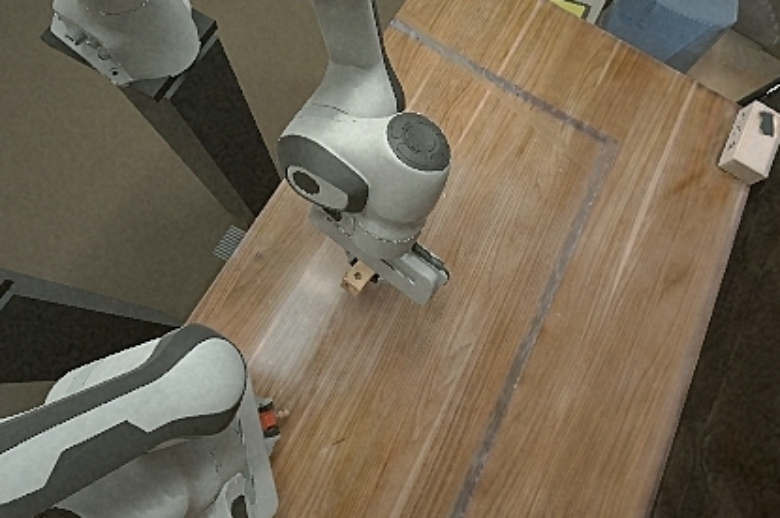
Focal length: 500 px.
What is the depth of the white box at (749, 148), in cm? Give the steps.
Physical size ≈ 14.8 cm
Endpoints: (738, 179), (766, 107)
Apparent size = sqrt((766 - 738)^2 + (179 - 107)^2) = 77 px
Distance from the camera = focal length * physical size / apparent size = 500 * 14.8 / 77 = 96.1 cm
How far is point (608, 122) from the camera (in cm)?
92.8
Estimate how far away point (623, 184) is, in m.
0.898
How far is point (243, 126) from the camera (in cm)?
111.6
